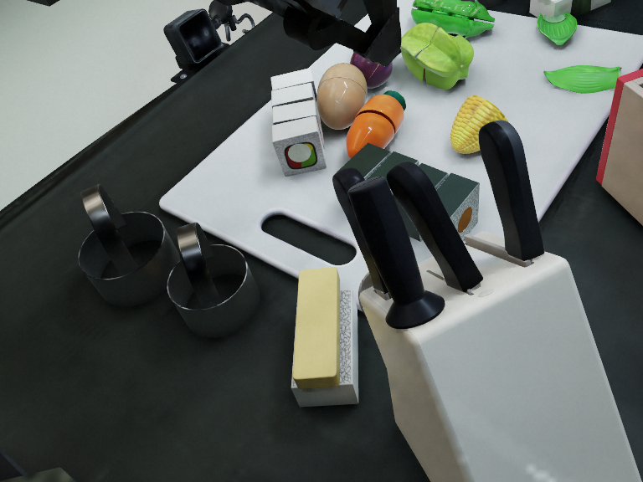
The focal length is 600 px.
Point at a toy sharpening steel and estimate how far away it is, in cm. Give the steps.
Position in the image: (414, 305)
Edges: (370, 178), (419, 325)
Size in pixels = √((419 − 370)² + (325 − 178)²) = 155 px
Real size ≈ 5.8 cm
Depth = focal length × real size / size in pixels = 600 × 5.8 / 155 = 22.5 cm
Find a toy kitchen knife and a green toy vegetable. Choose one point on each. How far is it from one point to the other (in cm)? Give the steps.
Toy kitchen knife: pixel (445, 246), depth ≈ 22.7 cm
Green toy vegetable: pixel (408, 43), depth ≈ 52.4 cm
Offset in the image plane ≈ 17.8 cm
Depth offset = 52.4 − 22.7 = 29.7 cm
Straight-line distance = √(offset in the image plane² + depth offset²) = √(17.8² + 29.7²) = 34.6 cm
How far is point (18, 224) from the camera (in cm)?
52.1
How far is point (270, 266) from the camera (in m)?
0.435
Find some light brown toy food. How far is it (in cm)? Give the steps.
Position in the image: (345, 71)
Edges: (323, 74), (366, 82)
Size in pixels = √((366 − 323)² + (82 − 74)²) = 44 px
Real size ≈ 3.7 cm
Depth = focal length × real size / size in pixels = 600 × 3.7 / 44 = 50.5 cm
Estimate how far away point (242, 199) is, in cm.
47.7
